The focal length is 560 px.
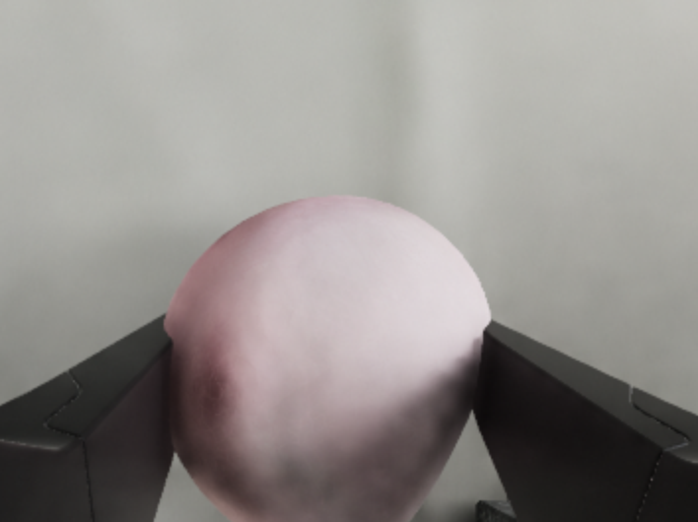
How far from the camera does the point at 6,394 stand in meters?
0.151

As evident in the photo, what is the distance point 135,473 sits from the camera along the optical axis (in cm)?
7.5

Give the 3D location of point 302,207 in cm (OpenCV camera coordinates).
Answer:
(-0.9, -0.9, 9.8)

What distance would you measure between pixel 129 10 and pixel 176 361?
0.480 feet

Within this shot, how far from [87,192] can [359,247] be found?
11.4 cm

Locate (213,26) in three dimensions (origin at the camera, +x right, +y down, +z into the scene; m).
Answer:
(-0.046, -0.079, 0.183)

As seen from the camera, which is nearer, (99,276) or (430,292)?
(430,292)

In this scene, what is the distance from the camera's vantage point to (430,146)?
17.9cm

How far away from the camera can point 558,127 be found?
0.609 feet

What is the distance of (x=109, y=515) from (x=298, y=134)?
13.3 cm

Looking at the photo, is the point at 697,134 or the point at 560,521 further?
the point at 697,134

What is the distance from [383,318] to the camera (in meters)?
0.088

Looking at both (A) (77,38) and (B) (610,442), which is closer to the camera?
(B) (610,442)

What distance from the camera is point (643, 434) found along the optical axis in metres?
0.070

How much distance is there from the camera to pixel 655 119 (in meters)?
0.189

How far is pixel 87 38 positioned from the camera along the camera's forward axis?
0.178m

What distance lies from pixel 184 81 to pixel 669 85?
0.157m
